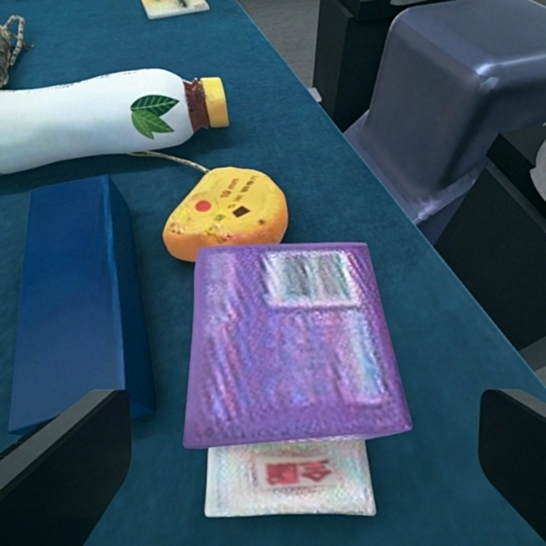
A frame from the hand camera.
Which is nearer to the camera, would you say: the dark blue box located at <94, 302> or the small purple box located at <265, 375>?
It looks like the small purple box is nearer.
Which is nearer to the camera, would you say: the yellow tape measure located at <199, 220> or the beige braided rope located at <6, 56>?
It looks like the yellow tape measure is nearer.
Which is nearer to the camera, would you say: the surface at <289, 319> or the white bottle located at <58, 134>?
It looks like the surface at <289, 319> is nearer.
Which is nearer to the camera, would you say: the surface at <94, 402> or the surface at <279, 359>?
It looks like the surface at <94, 402> is nearer.
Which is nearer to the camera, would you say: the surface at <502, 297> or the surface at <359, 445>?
It looks like the surface at <359, 445> is nearer.
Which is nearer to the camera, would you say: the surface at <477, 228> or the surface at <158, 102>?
It looks like the surface at <158, 102> is nearer.
